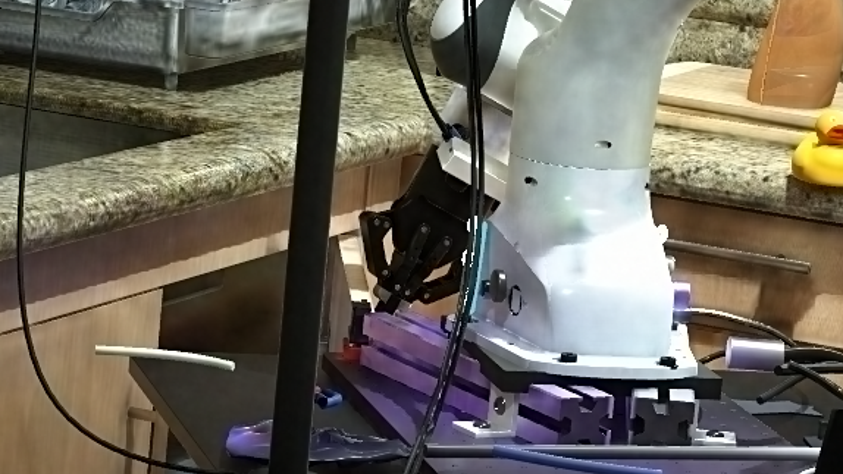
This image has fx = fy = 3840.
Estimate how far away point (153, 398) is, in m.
2.97
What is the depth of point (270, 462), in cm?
268.7
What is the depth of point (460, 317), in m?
2.88
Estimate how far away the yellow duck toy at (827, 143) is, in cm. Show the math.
Real size ~ 7.0 cm
Endpoints: (827, 111), (827, 186)
Size in pixels = 186 - 111 = 75 px
Distance from the camera = focal length * real size / size in pixels = 3840 * 7.0 / 75 = 358.4 cm
